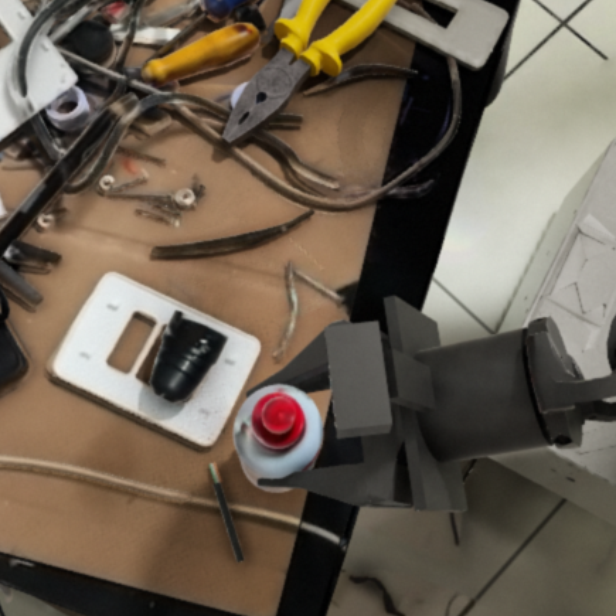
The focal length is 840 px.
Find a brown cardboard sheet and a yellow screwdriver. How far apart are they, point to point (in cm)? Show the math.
Brown cardboard sheet: pixel (115, 528), depth ≈ 52.7 cm
Yellow screwdriver: pixel (187, 65), depth ≈ 60.5 cm
Gap in the image plane ≈ 31.5 cm
Depth gap = 60.5 - 52.7 = 7.8 cm
Straight-line distance = sqrt(gap in the image plane^2 + depth gap^2) = sqrt(31.5^2 + 7.8^2) = 32.5 cm
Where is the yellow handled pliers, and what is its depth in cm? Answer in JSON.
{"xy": [289, 64], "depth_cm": 60.7}
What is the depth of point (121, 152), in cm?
60.2
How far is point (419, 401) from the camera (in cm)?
35.8
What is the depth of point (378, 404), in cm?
33.0
